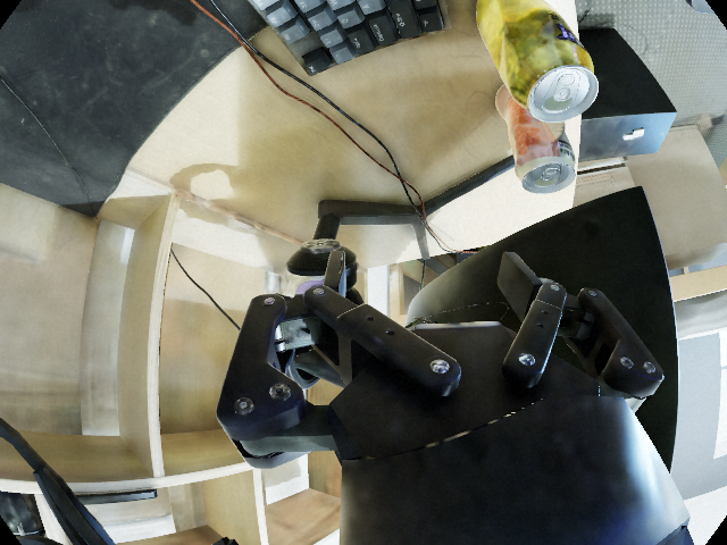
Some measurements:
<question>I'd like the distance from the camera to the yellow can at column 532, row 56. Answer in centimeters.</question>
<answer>12.5</answer>
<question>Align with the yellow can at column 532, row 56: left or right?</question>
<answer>right</answer>
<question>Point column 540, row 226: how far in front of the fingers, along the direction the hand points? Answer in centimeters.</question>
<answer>15.5</answer>
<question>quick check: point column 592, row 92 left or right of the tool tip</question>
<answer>right</answer>
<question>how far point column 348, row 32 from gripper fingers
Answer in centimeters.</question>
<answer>18.1</answer>
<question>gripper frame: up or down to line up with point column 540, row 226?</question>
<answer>down</answer>
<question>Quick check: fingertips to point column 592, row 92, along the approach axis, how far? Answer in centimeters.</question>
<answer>2.2</answer>
